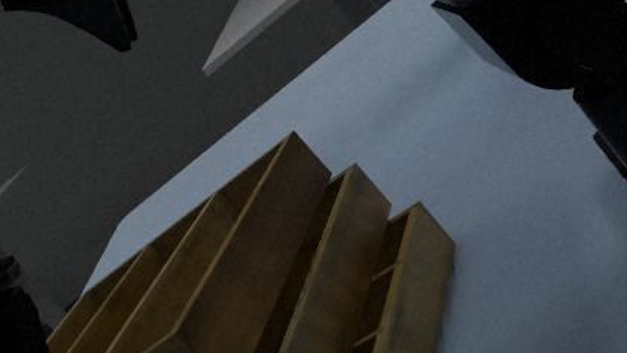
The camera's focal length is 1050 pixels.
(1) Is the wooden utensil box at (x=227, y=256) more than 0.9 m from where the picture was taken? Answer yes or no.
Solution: No
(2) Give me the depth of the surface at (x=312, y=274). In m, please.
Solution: Roughly 0.586 m
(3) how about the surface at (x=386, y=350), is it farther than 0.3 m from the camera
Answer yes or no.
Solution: Yes
